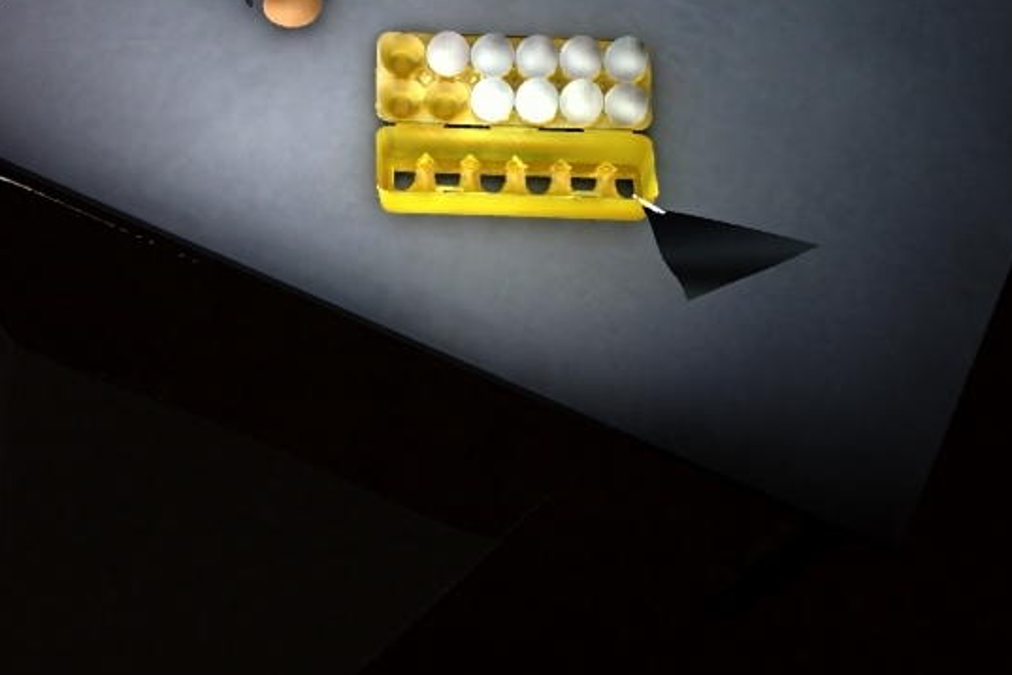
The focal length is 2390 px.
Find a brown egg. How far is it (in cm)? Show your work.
Position in the image: (304, 6)
Opposite edges: (263, 3), (322, 3)
Span in pixels = 322 − 263 = 59 px
Real span ≈ 5.6 cm
Depth = focal length × real span ÷ span in pixels = 2390 × 5.6 ÷ 59 = 226.8 cm
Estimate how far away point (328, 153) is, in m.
2.315
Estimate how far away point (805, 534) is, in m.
2.413
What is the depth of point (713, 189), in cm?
233.5
